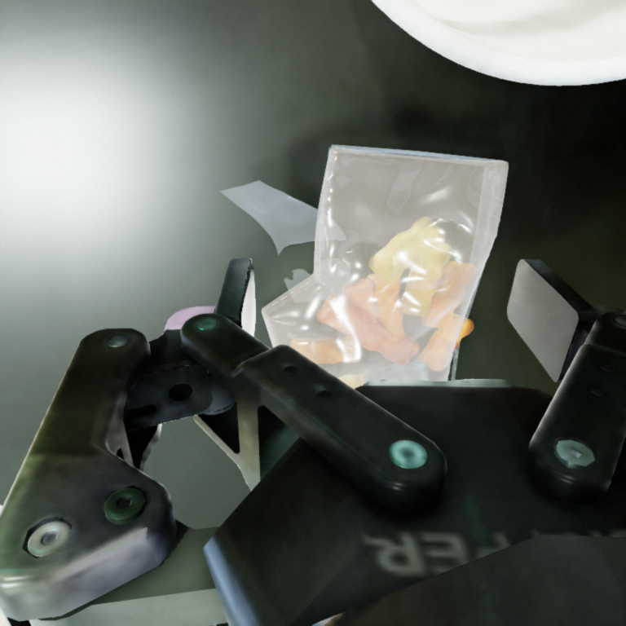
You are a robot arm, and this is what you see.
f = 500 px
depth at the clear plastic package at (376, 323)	8 in
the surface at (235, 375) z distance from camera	4 in
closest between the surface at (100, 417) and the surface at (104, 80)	the surface at (100, 417)
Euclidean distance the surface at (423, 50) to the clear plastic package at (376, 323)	4 in
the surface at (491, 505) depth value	3 in
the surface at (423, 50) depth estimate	7 in
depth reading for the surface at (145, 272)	8 in
